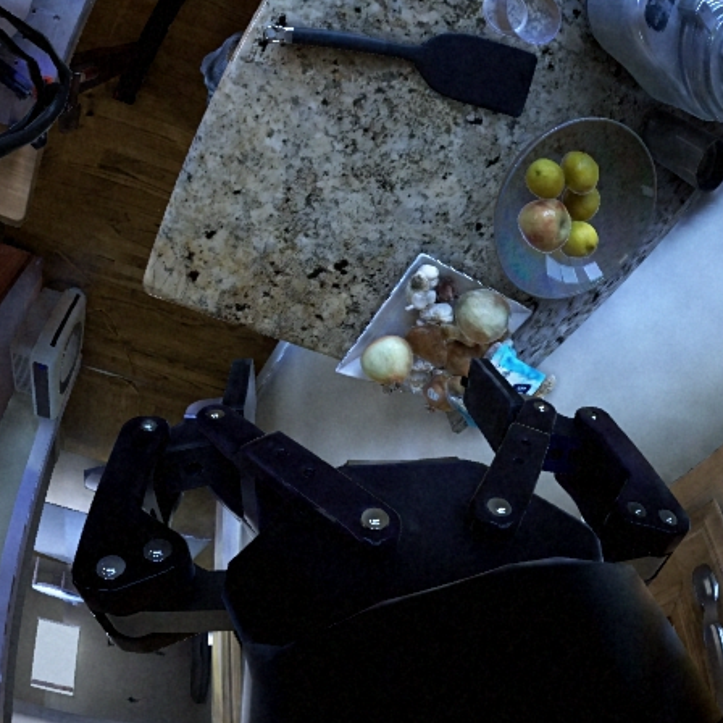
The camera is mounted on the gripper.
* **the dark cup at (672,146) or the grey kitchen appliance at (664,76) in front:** the grey kitchen appliance
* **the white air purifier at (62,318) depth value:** 132.9 cm
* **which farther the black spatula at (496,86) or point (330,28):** the black spatula at (496,86)
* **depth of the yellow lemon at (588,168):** 47.7 cm
